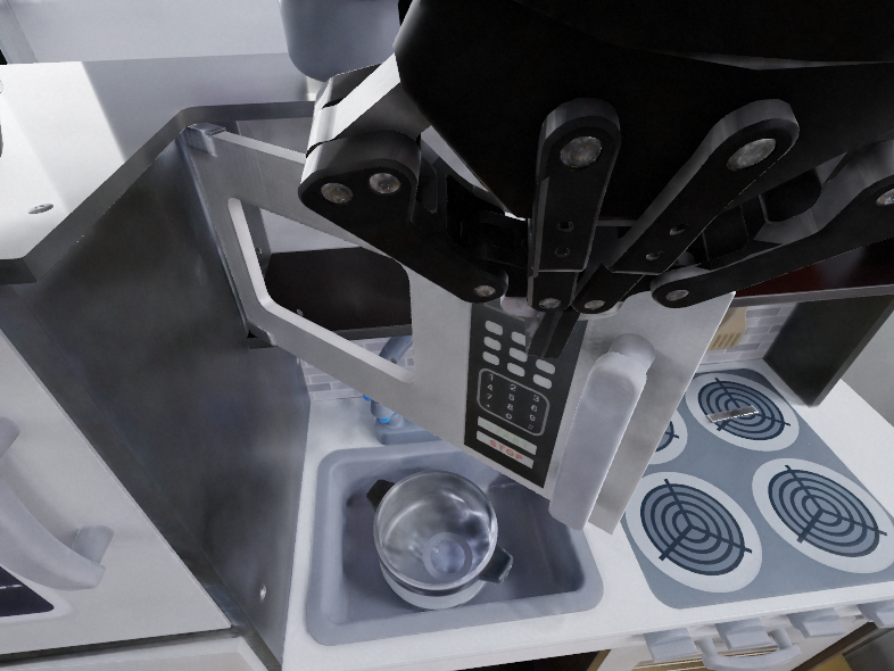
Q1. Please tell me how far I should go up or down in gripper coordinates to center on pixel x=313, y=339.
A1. up by 49 millimetres

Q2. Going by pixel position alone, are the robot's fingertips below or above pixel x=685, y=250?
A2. below

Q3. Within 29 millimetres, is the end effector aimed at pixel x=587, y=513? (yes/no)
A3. no

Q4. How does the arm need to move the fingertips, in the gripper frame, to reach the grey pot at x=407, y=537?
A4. left by 79 millimetres; down by 61 millimetres; forward by 402 millimetres

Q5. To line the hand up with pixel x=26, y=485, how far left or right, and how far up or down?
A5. left by 210 millimetres; down by 48 millimetres

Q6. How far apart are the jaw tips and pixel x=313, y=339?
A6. ~173 millimetres

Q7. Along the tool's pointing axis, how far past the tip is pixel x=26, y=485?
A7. ~43 millimetres

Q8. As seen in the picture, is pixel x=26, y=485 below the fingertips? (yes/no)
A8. yes

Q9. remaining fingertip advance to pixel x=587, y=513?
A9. ~46 millimetres

